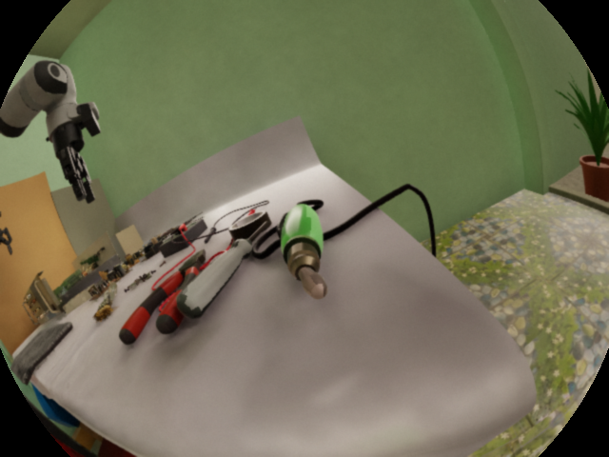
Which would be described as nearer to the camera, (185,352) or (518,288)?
(185,352)

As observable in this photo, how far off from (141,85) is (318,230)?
1.555 meters

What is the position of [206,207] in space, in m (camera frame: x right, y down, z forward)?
(-0.498, -0.109, 1.075)

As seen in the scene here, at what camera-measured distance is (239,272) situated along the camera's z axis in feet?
0.672

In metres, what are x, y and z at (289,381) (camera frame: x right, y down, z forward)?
(-0.006, 0.063, 0.078)

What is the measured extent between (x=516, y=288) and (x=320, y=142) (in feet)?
3.795

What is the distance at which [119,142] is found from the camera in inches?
41.20

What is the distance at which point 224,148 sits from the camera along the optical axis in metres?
1.096

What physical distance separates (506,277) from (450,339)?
1.059m

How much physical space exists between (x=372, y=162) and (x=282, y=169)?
48.1 centimetres

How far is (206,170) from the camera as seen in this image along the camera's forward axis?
3.660 feet

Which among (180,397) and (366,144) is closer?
(180,397)

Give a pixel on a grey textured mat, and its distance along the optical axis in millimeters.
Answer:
(68, 326), 228 millimeters

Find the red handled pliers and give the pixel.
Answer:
[171, 313]

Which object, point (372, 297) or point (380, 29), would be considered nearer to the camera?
point (372, 297)

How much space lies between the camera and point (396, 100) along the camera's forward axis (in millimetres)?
1006

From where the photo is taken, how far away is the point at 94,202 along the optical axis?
1.051 metres

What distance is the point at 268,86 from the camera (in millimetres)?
989

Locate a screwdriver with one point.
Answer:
(195, 307)

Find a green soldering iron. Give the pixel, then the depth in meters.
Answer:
[298, 236], 0.145 meters

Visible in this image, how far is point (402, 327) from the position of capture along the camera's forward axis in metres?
0.083
